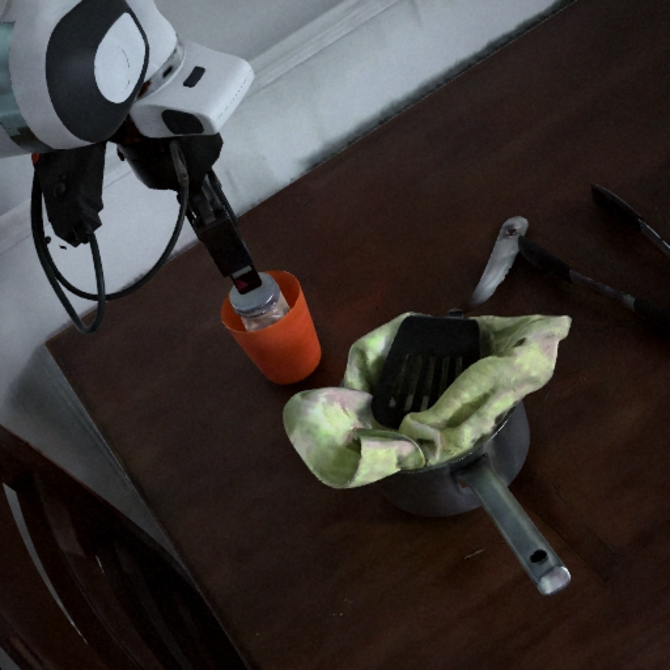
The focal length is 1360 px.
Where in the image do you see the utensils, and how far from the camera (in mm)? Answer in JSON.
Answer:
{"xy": [529, 250], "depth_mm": 1212}

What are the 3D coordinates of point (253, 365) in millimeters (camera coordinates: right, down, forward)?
(-77, 29, 1270)

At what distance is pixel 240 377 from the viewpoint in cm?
126.5

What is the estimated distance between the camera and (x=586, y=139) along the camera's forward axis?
132.9cm

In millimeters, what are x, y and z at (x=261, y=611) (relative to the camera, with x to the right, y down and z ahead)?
(-58, 218, 1068)

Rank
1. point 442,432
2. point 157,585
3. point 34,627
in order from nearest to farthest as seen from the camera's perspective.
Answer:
point 34,627
point 442,432
point 157,585

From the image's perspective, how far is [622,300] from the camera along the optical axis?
114.3 centimetres

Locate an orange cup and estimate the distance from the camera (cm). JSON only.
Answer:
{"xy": [291, 336], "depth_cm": 118.5}

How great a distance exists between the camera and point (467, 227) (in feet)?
4.267

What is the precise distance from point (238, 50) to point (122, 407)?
0.378m

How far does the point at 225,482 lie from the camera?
3.867ft

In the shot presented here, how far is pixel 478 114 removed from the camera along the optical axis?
141.9cm

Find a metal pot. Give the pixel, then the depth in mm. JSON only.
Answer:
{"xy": [461, 475], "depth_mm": 999}

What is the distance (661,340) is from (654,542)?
0.199 m

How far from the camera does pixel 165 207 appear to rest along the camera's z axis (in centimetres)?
140.8

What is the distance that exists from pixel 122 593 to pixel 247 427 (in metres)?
0.182

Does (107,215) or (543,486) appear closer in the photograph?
(543,486)

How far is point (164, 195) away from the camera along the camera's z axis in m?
1.400

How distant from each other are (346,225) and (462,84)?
22.7 cm

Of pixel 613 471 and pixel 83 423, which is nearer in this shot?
pixel 613 471
